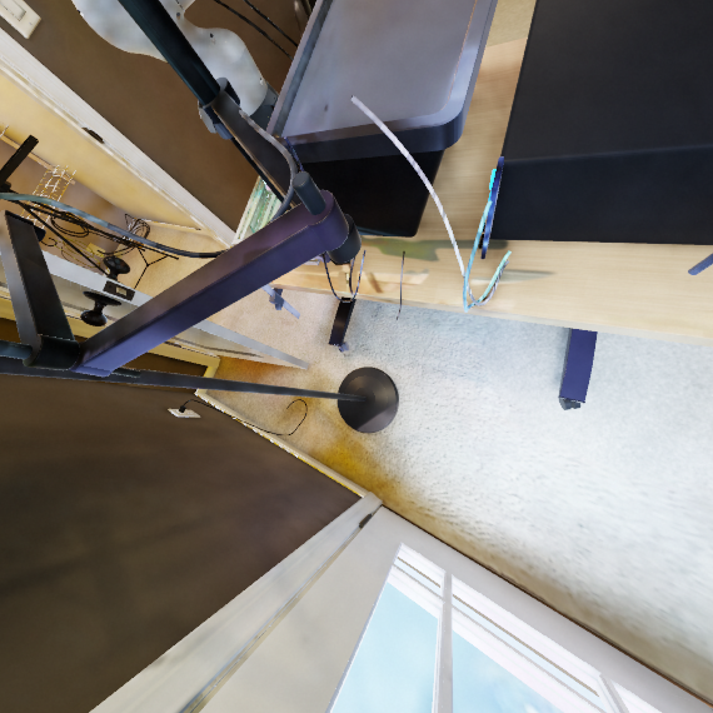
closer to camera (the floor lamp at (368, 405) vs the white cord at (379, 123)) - The white cord.
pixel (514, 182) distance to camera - 0.35 metres.
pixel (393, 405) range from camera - 1.17 metres.
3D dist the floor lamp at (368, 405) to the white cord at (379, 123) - 1.03 metres.
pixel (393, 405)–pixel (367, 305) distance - 0.51 metres.
